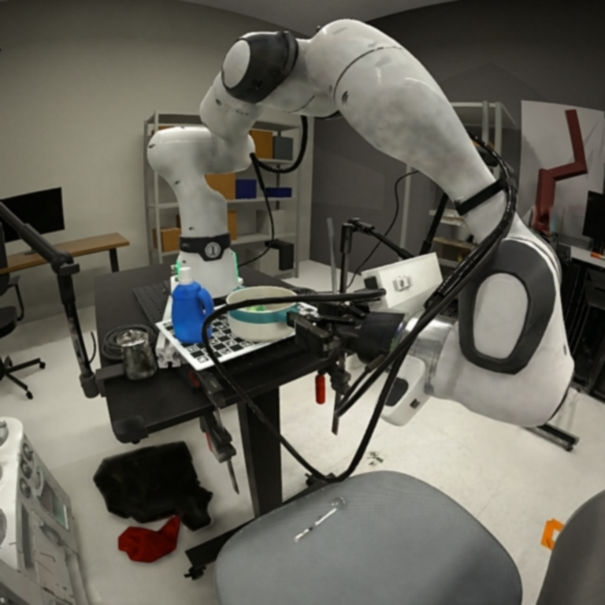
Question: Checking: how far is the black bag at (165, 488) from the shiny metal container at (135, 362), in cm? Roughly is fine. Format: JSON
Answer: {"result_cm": 80}

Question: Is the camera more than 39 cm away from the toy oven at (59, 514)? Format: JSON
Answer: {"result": true}

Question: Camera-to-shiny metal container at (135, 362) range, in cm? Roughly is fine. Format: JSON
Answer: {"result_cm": 46}

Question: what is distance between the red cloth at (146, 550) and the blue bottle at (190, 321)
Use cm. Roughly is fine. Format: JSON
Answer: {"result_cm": 90}

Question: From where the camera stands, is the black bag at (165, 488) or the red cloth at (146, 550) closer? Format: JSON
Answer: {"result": "red cloth"}

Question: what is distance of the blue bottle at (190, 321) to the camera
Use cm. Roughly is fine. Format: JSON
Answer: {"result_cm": 47}

